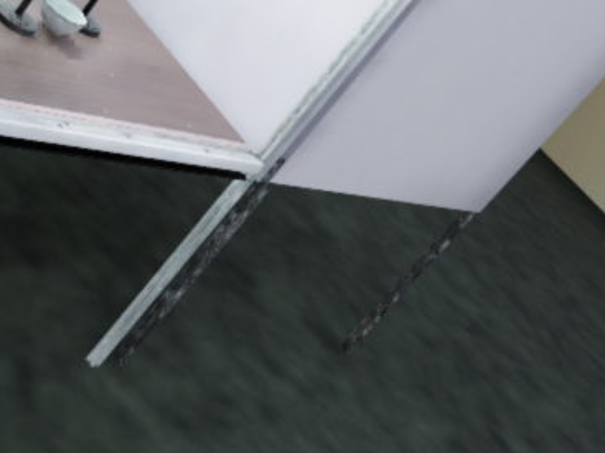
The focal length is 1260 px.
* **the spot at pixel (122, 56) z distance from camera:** 295 cm
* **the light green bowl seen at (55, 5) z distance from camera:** 281 cm
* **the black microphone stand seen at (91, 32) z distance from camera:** 290 cm
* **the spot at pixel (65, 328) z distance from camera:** 338 cm
